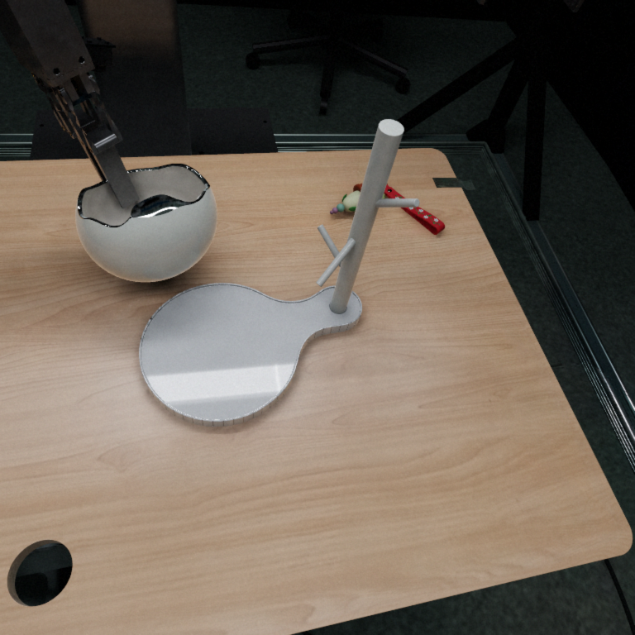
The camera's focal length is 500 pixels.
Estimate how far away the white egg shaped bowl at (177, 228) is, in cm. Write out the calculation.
Actual size ≈ 13.2 cm
Opposite edges: (78, 234), (217, 215)
Apparent size = √((217 - 78)² + (234 - 215)²) = 140 px
Distance = focal length × actual size / apparent size = 500 × 13.2 / 140 = 47.1 cm
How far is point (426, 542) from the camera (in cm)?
46.6
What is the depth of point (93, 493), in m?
0.45
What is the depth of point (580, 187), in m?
1.78
